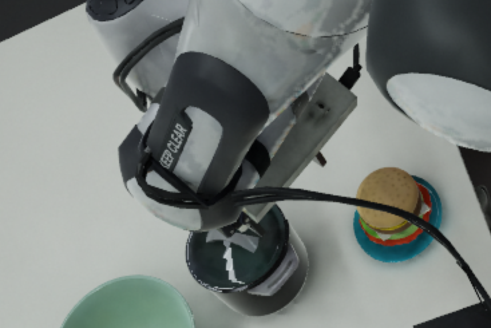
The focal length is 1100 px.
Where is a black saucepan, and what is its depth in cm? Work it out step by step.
Location: (273, 284)
Opposite edges: (239, 313), (296, 234)
Size in pixels = √((296 − 239)² + (313 − 234)²) = 97 px
Real size ≈ 10.6 cm
Depth = focal length × real size ÷ size in pixels = 1100 × 10.6 ÷ 97 = 120.2 cm
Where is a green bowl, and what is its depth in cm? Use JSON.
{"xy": [90, 325], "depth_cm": 118.5}
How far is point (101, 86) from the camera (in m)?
1.406
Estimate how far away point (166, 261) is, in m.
1.260
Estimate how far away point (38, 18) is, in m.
2.639
